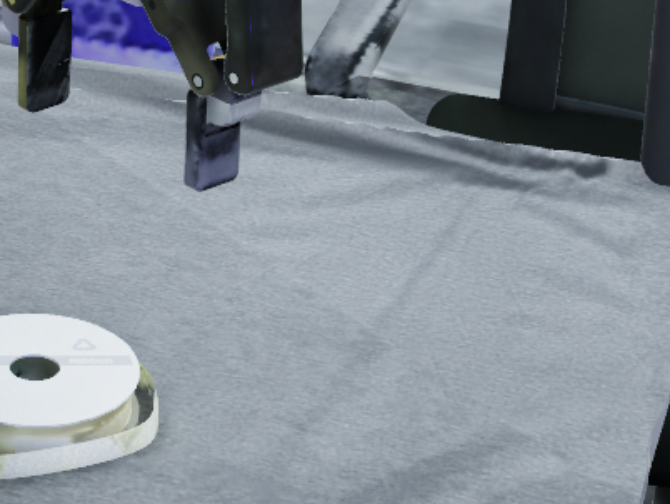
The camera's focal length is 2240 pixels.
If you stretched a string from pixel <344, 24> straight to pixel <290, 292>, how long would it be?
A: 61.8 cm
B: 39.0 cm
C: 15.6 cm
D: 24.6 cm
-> A
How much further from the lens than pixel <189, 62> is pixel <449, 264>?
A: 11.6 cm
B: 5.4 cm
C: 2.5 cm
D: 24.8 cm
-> D
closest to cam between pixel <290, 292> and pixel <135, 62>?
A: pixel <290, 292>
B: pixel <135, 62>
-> A
